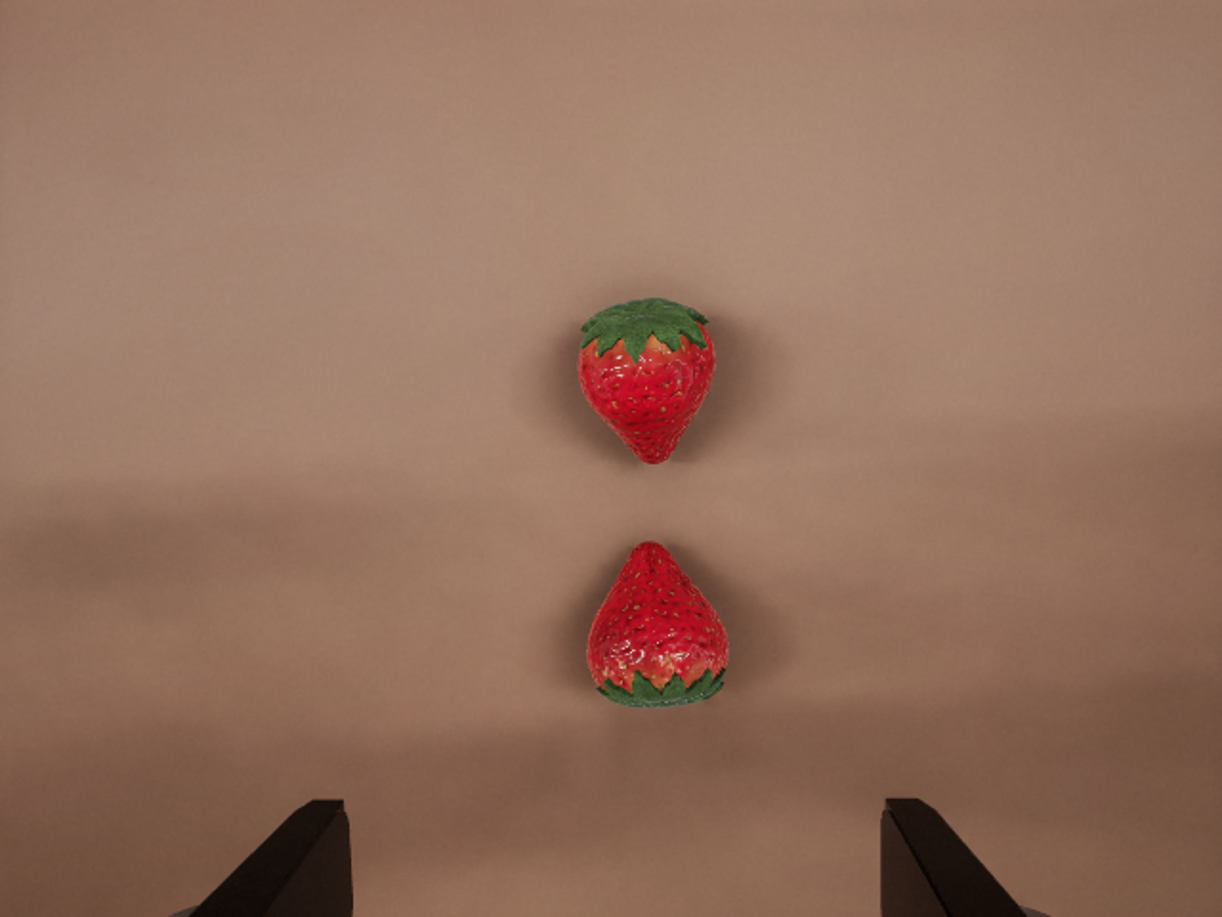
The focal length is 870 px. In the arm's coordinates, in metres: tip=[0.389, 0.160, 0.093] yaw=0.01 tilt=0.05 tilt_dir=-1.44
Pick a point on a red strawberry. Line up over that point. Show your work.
Red strawberry: pixel (659, 637)
Going straight down, the gripper lands at: (622, 704)
Error right in the image ≈ 0.009 m
Error up in the image ≈ 0.020 m
Image right, in the arm's axes = (cos(yaw), sin(yaw)) = (cos(0.01), sin(0.01)) = (1.000, 0.010)
Image up, in the arm's axes = (-sin(yaw), cos(yaw)) = (-0.010, 1.000)
Move = error right × image right + error up × image up = 0.009 × (1.000, 0.010) + 0.020 × (-0.010, 1.000) = (0.009, 0.020) m
Goal = tip + move = (0.389, 0.160) + (0.009, 0.020) = (0.398, 0.180) m
Distance to move = √(0.009² + 0.020²) = 0.022 m
Lined up before moving (within 0.02 m)? 0.022 ≥ 0.02, so no
